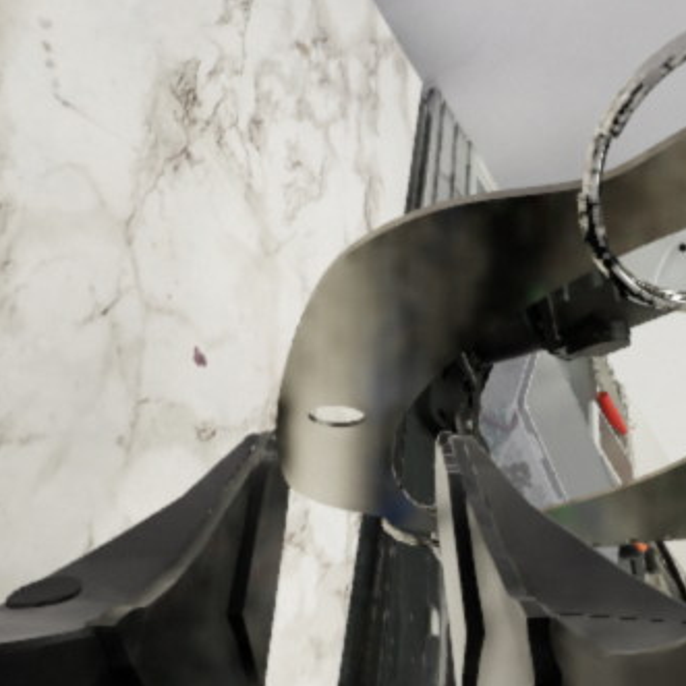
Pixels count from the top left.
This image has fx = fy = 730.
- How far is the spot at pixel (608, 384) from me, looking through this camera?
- 100.1 centimeters
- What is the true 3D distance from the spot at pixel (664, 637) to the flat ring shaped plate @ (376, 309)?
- 4.1 centimeters
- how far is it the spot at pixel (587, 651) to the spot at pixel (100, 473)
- 23.9 centimeters
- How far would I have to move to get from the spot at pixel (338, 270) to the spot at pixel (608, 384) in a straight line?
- 99.9 centimeters
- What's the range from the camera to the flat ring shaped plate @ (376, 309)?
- 8.1 centimeters
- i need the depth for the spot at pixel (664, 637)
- 6.0 centimeters
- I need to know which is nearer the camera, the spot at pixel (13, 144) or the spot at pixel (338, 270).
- the spot at pixel (338, 270)
